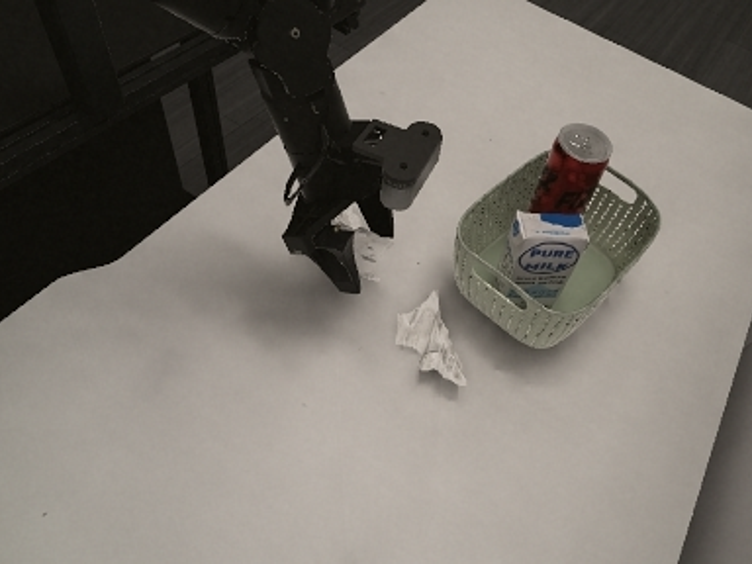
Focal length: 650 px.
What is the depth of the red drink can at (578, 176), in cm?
63.9
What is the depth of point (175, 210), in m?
1.234
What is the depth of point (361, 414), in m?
0.576
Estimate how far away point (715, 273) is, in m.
0.769
